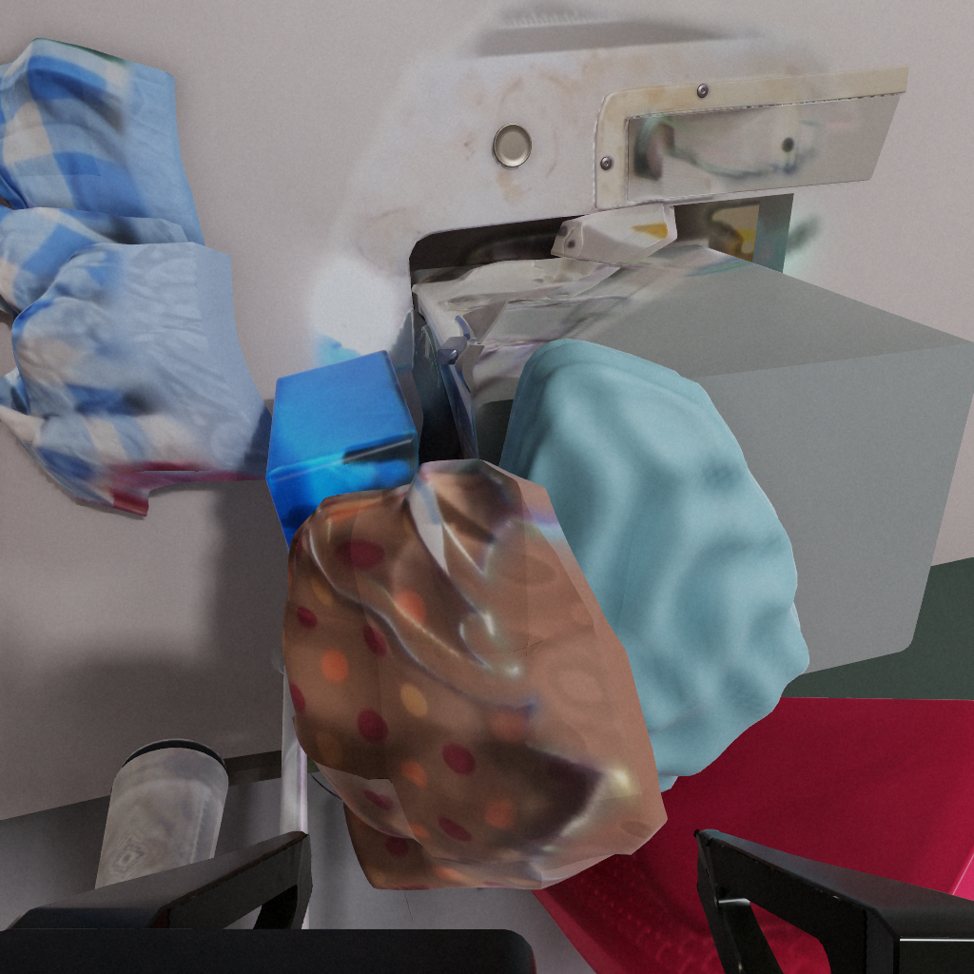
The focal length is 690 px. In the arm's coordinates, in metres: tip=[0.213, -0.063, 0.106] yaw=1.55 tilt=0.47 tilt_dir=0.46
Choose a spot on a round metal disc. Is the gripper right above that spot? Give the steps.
Round metal disc: at (508, 145)
Going straight down, the gripper lands at: (460, 703)
Offset right in the image ≈ 0.091 m
Offset up in the image ≈ 0.151 m
Image right, in the arm's axes = (cos(yaw), sin(yaw)) = (cos(1.55), sin(1.55)) = (0.021, 1.000)
Image up, in the arm's axes = (-sin(yaw), cos(yaw)) = (-1.000, 0.021)
Move = offset right × image right + offset up × image up = 0.091 × (0.021, 1.000) + 0.151 × (-1.000, 0.021) = (-0.149, 0.094) m
Goal = tip + move = (0.213, -0.063) + (-0.149, 0.094) = (0.064, 0.031) m
Length of the move = √((-0.149)² + 0.094²) = 0.176 m
Lined up (within 0.02 m)? 0.176 ≥ 0.02, so no
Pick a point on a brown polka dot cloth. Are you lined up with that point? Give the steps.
Brown polka dot cloth: at (388, 614)
Going straight down, the gripper lands at: (460, 703)
Offset right in the image ≈ -0.018 m
Offset up in the image ≈ 0.020 m
Image right, in the arm's axes = (cos(yaw), sin(yaw)) = (cos(1.55), sin(1.55)) = (0.021, 1.000)
Image up, in the arm's axes = (-sin(yaw), cos(yaw)) = (-1.000, 0.021)
Move = offset right × image right + offset up × image up = -0.018 × (0.021, 1.000) + 0.020 × (-1.000, 0.021) = (-0.020, -0.018) m
Goal = tip + move = (0.213, -0.063) + (-0.020, -0.018) = (0.193, -0.081) m
Length of the move = √((-0.020)² + (-0.018)²) = 0.027 m
Lined up (within 0.02 m)? 0.027 ≥ 0.02, so no
